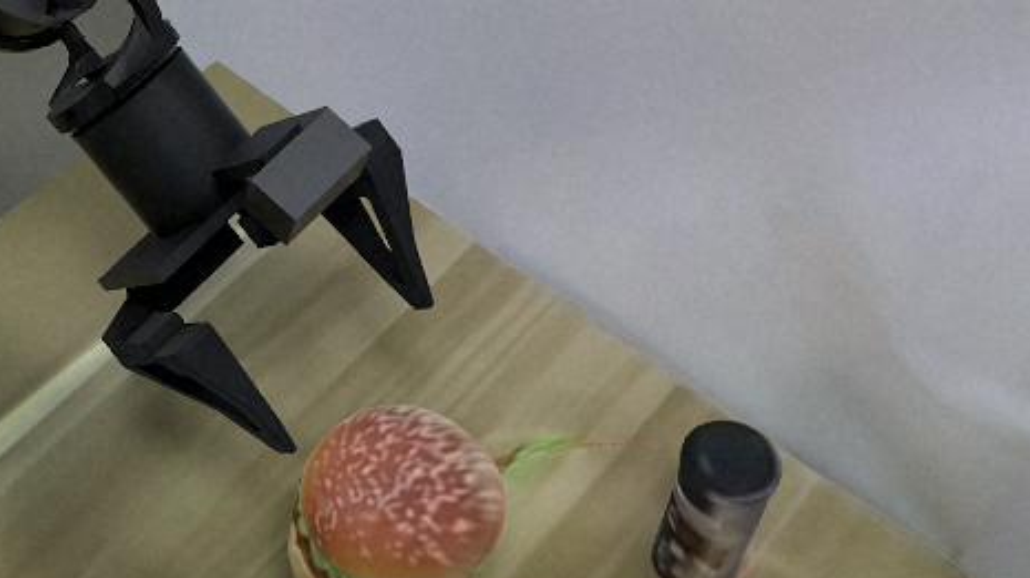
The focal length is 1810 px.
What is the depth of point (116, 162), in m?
0.714
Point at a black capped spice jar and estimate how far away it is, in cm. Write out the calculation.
Location: (698, 559)
Endpoints: (656, 538), (739, 568)
Size in the image = √((739 - 656)² + (568 - 538)²) = 88 px
Real size ≈ 4.2 cm
Depth = focal length · real size / size in the image = 1810 · 4.2 / 88 = 86.4 cm
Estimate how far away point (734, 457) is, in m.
0.815
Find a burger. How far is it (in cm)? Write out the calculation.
Location: (355, 512)
Endpoints: (301, 475), (483, 566)
Size in the image = √((483 - 301)² + (566 - 475)²) = 203 px
Real size ≈ 9.3 cm
Depth = focal length · real size / size in the image = 1810 · 9.3 / 203 = 82.9 cm
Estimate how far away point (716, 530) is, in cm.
83.1
